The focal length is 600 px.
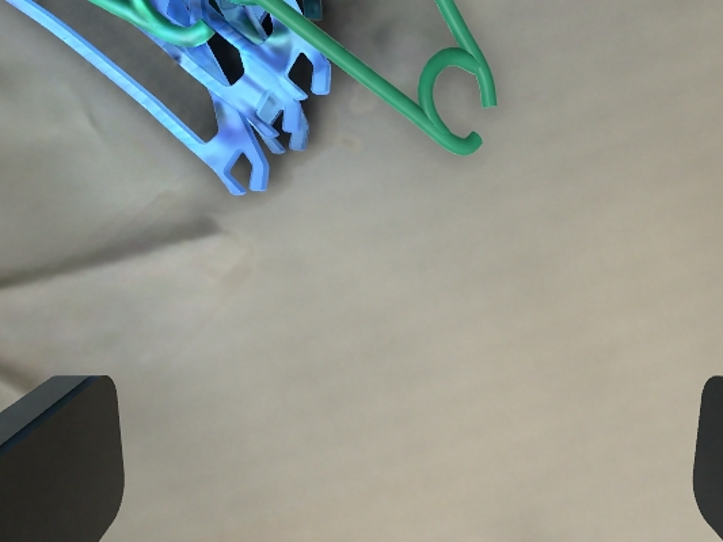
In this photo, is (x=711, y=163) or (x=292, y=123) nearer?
(x=292, y=123)

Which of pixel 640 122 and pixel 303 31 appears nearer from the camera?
pixel 303 31

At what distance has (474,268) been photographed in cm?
31.3

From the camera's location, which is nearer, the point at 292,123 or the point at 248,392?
the point at 292,123

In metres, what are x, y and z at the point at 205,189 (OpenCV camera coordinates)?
(-0.079, -0.042, 0.308)

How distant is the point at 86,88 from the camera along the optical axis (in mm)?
302

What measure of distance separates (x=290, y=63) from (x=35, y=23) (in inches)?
5.17

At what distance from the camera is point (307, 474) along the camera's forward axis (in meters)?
0.336

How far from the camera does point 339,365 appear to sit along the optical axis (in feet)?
1.063

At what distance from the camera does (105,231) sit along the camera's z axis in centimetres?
31.5

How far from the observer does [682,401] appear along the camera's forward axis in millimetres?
326

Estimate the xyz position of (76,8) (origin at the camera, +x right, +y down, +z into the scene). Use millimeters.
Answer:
(-138, -127, 294)

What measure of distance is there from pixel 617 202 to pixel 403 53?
13.4 cm

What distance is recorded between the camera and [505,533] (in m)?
0.339

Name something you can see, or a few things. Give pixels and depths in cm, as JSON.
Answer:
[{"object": "green plastic hanger", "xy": [282, 12], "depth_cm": 23.8}]

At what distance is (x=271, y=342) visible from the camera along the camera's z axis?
0.323 metres

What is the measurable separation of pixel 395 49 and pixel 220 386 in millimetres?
199

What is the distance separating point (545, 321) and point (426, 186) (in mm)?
97
